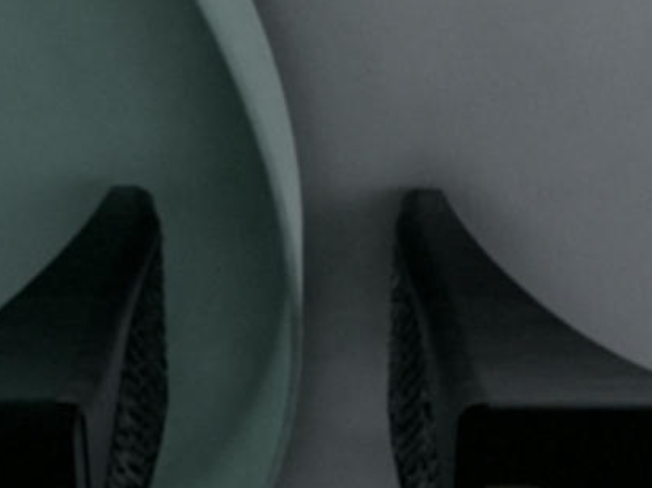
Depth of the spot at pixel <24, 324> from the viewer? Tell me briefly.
163 mm or so.
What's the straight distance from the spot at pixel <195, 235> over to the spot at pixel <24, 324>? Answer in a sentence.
That's roughly 54 mm.
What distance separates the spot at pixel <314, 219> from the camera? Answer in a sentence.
The spot at pixel <314, 219> sits about 211 mm away.
